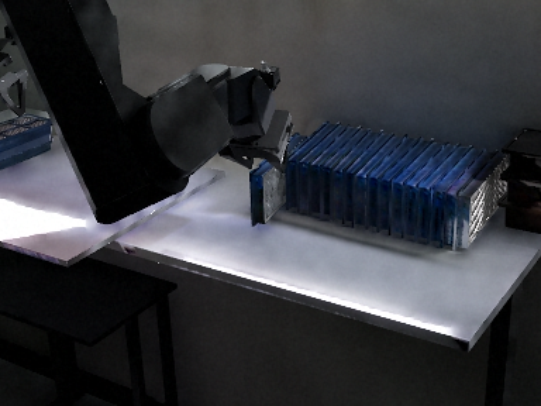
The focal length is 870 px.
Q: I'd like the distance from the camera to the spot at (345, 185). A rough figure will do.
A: 4 feet.
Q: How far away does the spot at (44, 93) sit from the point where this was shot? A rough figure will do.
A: 3 feet.
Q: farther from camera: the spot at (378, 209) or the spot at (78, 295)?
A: The spot at (78, 295).
